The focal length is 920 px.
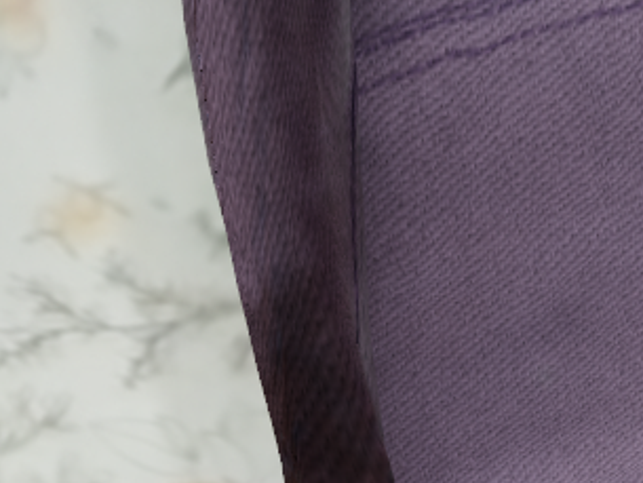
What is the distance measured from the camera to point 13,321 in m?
0.21

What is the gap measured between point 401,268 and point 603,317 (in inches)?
1.58

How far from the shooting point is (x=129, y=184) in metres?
0.19

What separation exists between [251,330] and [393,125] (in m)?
0.06

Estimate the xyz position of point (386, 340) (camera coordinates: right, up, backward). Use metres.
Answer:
(0.011, -0.016, -0.150)

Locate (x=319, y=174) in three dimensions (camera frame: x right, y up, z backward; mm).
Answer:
(0, 7, -92)

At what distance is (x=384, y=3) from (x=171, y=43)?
57 mm

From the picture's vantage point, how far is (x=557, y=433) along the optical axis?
0.17m

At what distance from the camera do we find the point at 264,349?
7.9 centimetres

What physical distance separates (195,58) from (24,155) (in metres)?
0.12

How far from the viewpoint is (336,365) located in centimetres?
8.4

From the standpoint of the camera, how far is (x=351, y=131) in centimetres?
12.6

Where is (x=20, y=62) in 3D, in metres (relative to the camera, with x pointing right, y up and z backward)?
(-0.059, 0.035, -0.179)

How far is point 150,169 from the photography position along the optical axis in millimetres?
184

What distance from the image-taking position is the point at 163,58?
0.568ft

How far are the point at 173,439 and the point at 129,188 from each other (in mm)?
62

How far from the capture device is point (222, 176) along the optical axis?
2.92 inches
